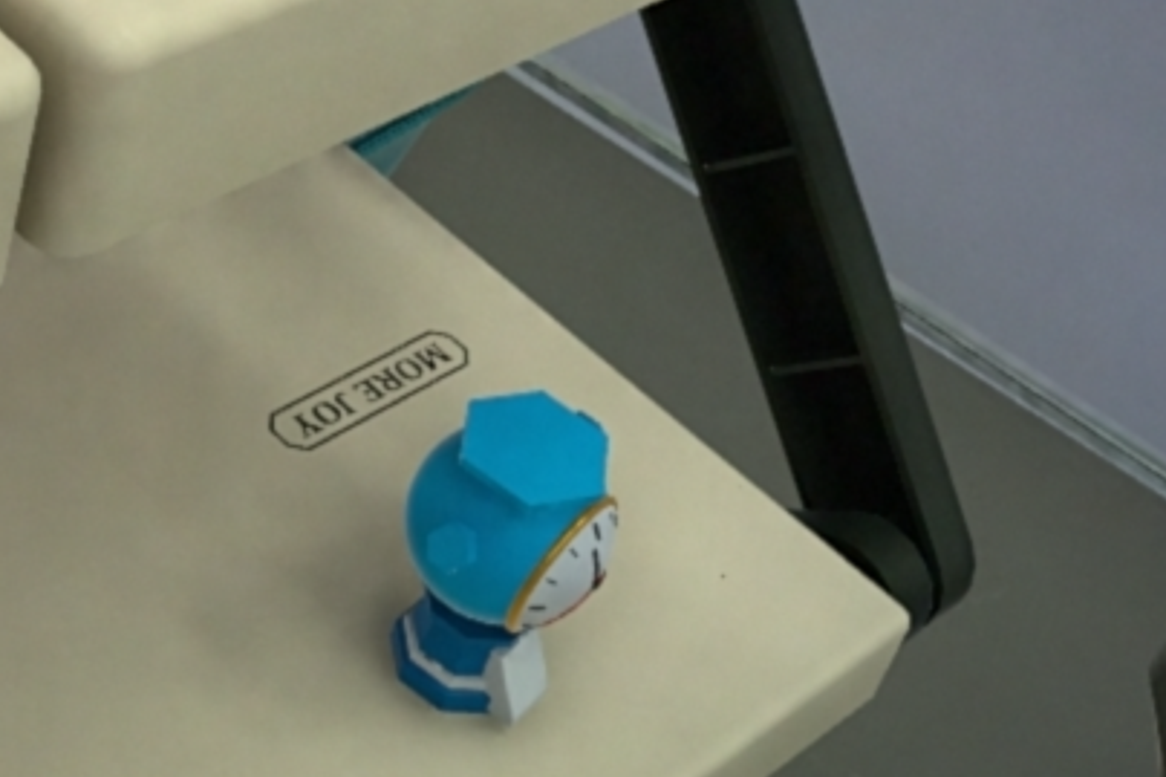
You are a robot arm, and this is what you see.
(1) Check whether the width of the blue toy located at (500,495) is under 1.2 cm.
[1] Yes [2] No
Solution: [2]
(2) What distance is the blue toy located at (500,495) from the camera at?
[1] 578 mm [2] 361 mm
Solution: [2]
